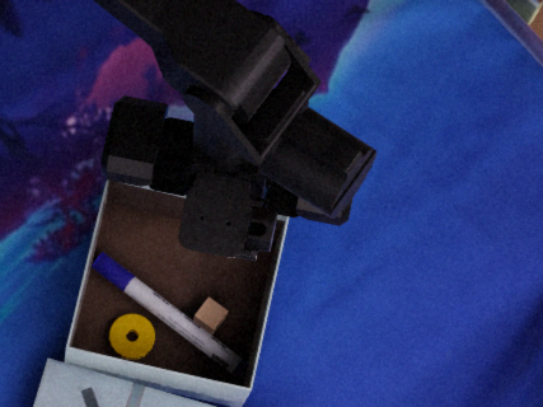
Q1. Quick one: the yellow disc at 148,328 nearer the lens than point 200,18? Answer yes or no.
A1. no

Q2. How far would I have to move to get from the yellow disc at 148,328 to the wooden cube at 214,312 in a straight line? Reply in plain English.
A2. The yellow disc at 148,328 and the wooden cube at 214,312 sit about 0.05 m from each other.

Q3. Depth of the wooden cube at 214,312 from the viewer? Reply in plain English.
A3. The wooden cube at 214,312 lies at roughly 2.01 m from the camera.

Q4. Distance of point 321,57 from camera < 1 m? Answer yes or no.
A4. no

